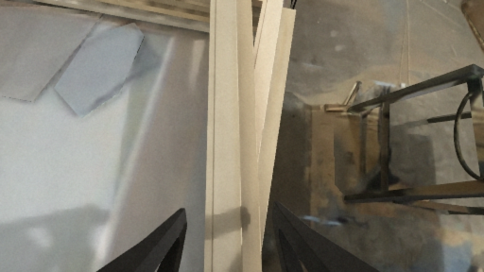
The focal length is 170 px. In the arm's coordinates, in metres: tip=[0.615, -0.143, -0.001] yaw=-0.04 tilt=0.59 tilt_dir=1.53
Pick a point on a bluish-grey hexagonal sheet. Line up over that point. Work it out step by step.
Bluish-grey hexagonal sheet: at (116, 49)
Where the gripper would land: (230, 208)
Gap right in the picture ≈ -0.150 m
Gap up in the picture ≈ 0.187 m
Picture right, in the arm's axes = (cos(yaw), sin(yaw)) = (cos(-0.04), sin(-0.04)) = (0.999, -0.040)
Picture up, in the arm's axes = (-sin(yaw), cos(yaw)) = (0.040, 0.999)
Move = gap right × picture right + gap up × picture up = -0.150 × (0.999, -0.040) + 0.187 × (0.040, 0.999) = (-0.142, 0.193) m
New position = tip + move = (0.615, -0.143) + (-0.142, 0.193) = (0.473, 0.050) m
Distance to move = √((-0.142)² + 0.193²) = 0.240 m
Lined up already (within 0.02 m)? 0.240 ≥ 0.02, so no
